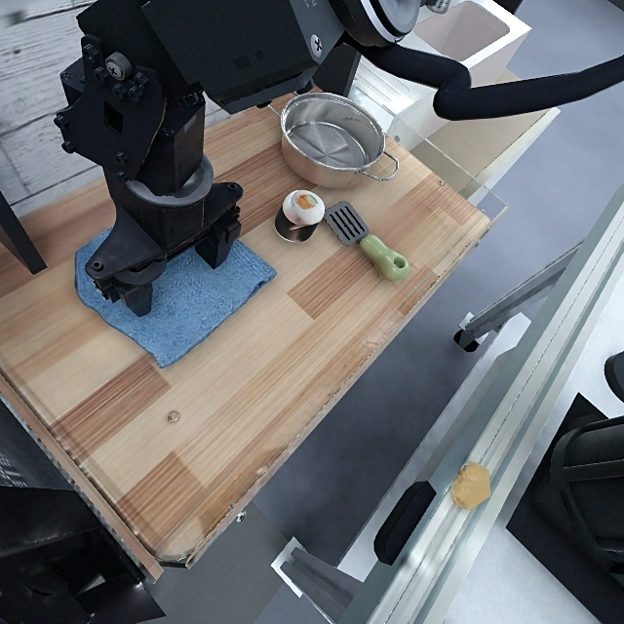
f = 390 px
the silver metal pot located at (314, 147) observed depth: 37.1 centimetres
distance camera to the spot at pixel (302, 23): 7.4 centimetres
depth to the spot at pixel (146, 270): 21.3 centimetres
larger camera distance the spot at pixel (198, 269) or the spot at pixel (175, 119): The spot at pixel (198, 269)
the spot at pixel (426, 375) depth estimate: 87.6 centimetres
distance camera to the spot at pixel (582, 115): 153.5 centimetres
